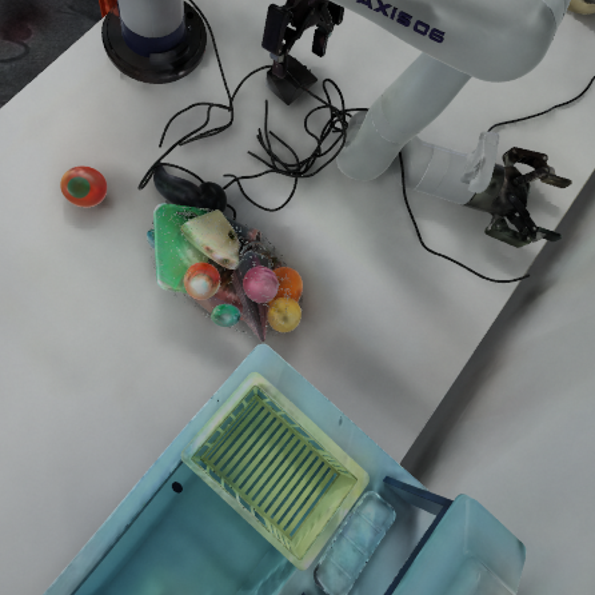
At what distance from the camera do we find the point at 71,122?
0.771 meters

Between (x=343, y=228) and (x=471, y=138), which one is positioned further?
(x=471, y=138)

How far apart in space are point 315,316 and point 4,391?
42.6 cm

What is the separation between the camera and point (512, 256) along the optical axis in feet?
2.802

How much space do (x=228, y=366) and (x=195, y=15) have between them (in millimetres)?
547

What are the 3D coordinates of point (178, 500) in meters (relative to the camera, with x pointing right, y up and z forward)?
(-0.152, -0.257, 0.695)

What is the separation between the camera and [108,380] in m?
0.714

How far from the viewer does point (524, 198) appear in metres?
0.820

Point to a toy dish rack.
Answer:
(327, 499)

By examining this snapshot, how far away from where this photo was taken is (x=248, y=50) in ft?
2.769

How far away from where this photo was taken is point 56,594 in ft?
1.858

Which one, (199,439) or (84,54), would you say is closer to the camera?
(199,439)

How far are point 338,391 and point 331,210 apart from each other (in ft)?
0.875

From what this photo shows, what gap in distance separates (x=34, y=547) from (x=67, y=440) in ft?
0.418

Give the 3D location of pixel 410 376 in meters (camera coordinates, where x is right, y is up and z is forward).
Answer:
(0.158, -0.111, 0.789)

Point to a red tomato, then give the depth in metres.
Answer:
(87,184), 0.712 metres

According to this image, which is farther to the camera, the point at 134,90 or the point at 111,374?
the point at 134,90

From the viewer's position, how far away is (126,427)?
708mm

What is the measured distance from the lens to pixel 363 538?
0.633 metres
